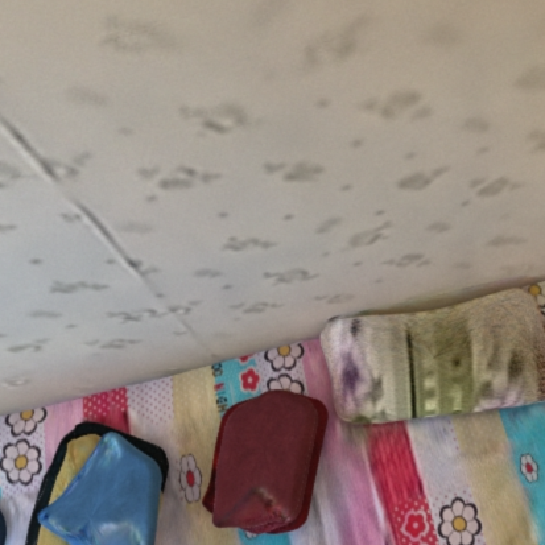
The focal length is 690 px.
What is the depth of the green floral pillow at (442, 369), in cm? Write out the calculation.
Physical span ~ 22.9 cm
Endpoints: (432, 310), (450, 415)
Apparent span = sqrt((450 - 432)**2 + (415 - 310)**2) = 107 px
Depth = focal length * physical span / apparent span = 690 * 22.9 / 107 = 147.7 cm
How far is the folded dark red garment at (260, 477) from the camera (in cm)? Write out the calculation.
Physical span ~ 28.6 cm
Endpoints: (250, 532), (278, 389)
Apparent span = sqrt((278 - 250)**2 + (532 - 389)**2) = 146 px
Depth = focal length * physical span / apparent span = 690 * 28.6 / 146 = 135.2 cm
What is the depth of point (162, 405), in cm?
153.8
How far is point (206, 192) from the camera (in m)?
0.982
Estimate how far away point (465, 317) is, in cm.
149.3
